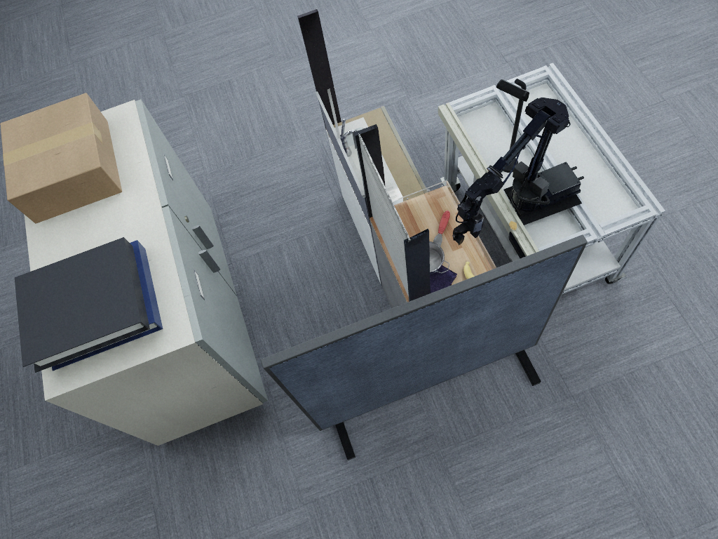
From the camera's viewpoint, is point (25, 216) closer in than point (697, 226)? Yes.
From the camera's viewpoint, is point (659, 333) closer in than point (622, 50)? Yes.
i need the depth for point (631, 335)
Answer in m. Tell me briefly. Around 2.10 m.
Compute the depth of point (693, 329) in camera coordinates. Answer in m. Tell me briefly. Looks like 2.08 m.
